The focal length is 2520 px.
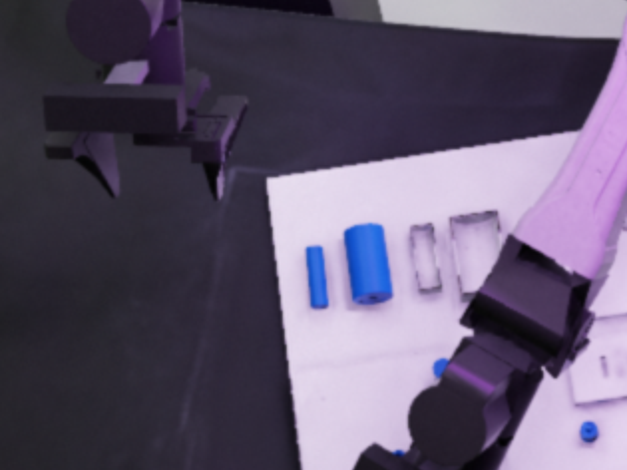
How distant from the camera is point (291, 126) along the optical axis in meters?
2.06

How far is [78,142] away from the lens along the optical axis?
5.689ft

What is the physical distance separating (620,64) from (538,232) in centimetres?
12.6

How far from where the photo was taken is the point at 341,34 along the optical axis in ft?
6.81

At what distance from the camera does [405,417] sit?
1.95 meters

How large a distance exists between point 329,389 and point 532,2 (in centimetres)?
78.3

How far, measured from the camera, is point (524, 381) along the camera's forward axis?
1.75 metres

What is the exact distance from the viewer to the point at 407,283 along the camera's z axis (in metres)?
2.00

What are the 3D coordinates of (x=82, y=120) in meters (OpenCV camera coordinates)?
(-0.152, -0.075, 1.655)

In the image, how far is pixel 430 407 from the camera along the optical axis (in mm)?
1693

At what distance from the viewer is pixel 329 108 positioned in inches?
80.97

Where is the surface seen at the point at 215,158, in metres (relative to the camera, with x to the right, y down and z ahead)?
(-0.066, -0.052, 1.704)

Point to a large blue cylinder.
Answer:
[357,239]
